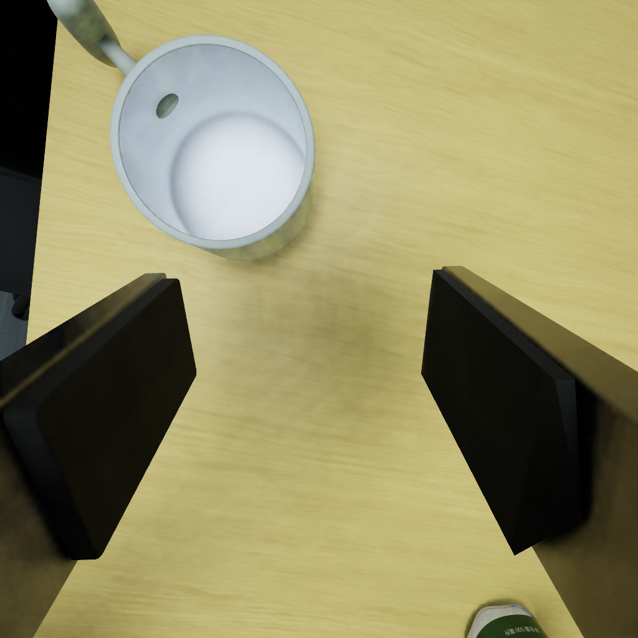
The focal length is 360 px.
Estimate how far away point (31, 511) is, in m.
0.036
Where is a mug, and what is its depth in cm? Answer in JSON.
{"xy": [238, 152], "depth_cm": 21.8}
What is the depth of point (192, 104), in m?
0.183
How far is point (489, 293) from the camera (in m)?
0.057
